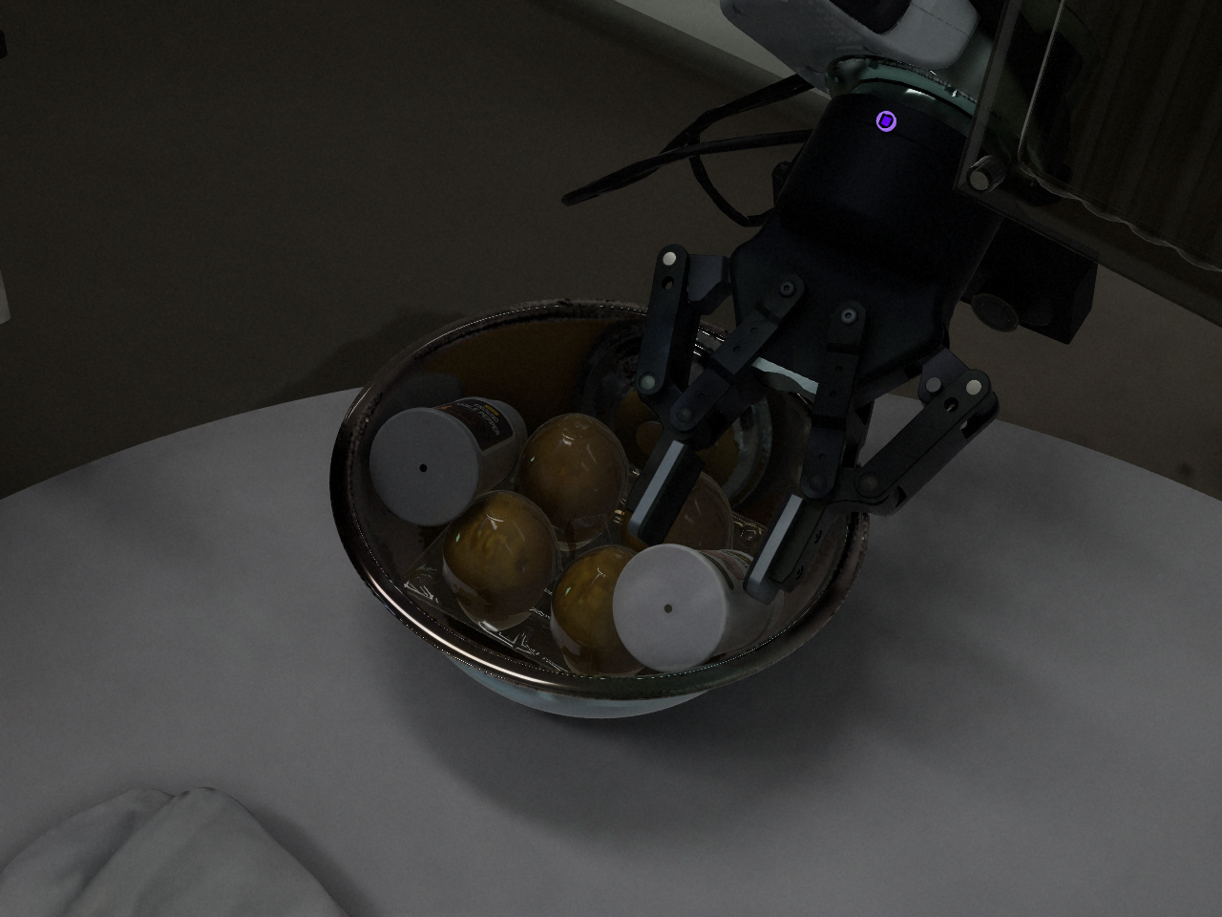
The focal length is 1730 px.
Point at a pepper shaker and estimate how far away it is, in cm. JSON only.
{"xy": [450, 452], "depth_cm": 63.5}
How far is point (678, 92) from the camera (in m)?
2.22
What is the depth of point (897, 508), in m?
0.60
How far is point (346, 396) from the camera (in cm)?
77.1
